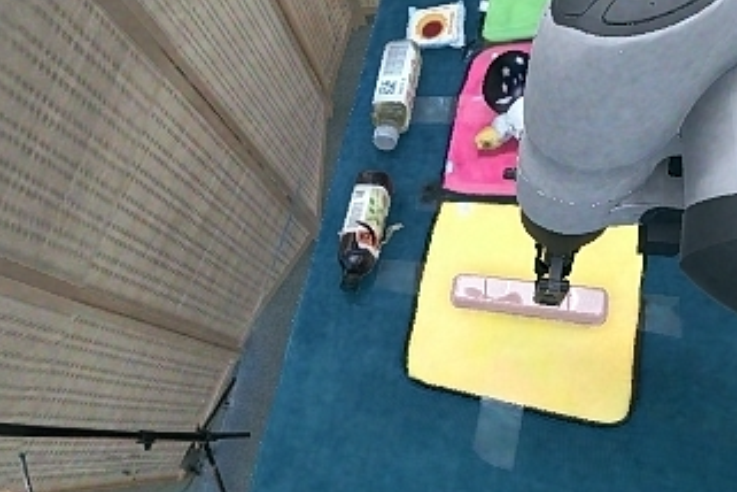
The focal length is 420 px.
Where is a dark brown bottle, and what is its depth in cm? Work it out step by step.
Position in the image: (375, 201)
Edge pixels: (354, 277), (388, 177)
Size in pixels = √((388 - 354)² + (277 - 177)²) = 106 px
True size ≈ 16.9 cm
Depth = focal length × true size / size in pixels = 420 × 16.9 / 106 = 67.0 cm
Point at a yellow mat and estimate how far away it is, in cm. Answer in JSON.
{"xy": [588, 357], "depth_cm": 55.1}
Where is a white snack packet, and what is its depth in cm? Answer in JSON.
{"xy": [437, 26], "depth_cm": 75.9}
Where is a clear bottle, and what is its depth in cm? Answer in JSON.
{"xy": [398, 74], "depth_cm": 70.3}
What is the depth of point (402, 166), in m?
0.720
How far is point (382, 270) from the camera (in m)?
0.677
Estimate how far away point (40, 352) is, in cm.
92.3
